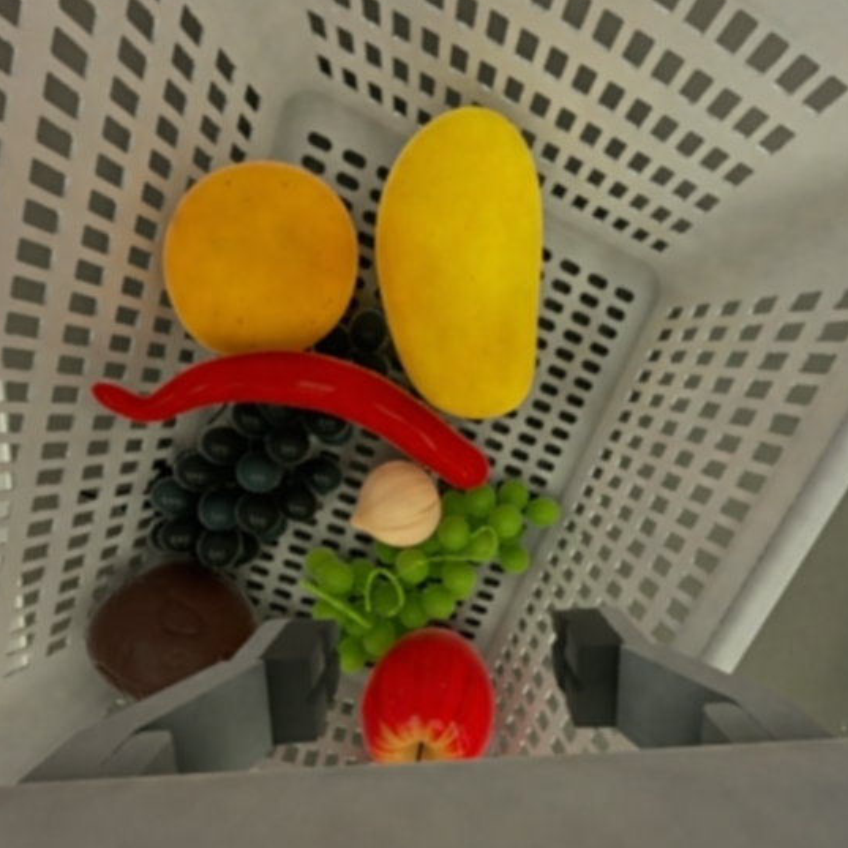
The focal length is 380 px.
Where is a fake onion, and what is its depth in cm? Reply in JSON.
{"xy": [409, 495], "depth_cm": 16.8}
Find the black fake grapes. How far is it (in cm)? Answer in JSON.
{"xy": [212, 539], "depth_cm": 17.3}
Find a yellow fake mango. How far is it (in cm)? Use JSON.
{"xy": [442, 240], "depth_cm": 12.9}
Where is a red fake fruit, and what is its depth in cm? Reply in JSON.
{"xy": [405, 698], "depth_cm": 16.9}
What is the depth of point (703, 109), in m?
0.12
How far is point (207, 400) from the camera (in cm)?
13.3
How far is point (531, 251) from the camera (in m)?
0.14
